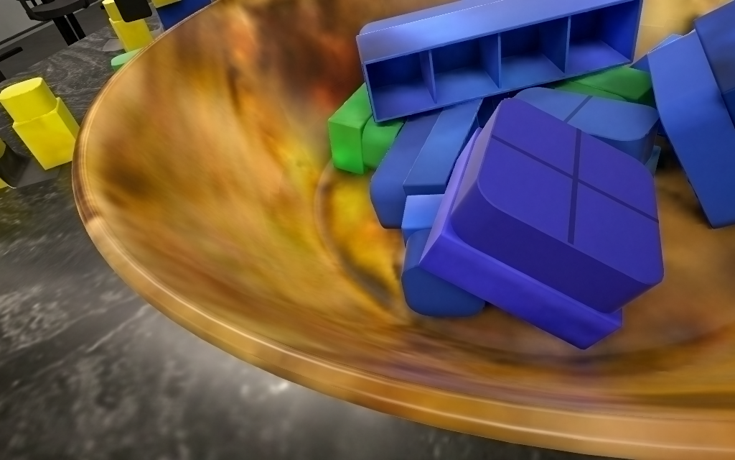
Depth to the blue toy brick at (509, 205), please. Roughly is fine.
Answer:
13 cm.
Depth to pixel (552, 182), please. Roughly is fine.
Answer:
15 cm.
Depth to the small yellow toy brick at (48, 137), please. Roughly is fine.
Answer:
34 cm.
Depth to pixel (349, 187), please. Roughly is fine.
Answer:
25 cm.
